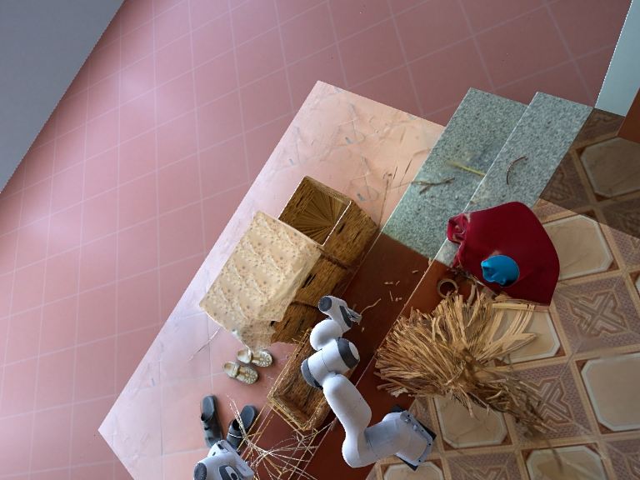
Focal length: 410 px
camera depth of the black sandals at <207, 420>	2.40 m
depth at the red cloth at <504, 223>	1.76 m
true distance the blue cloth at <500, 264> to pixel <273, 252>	0.99 m
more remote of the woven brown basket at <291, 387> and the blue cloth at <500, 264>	the woven brown basket
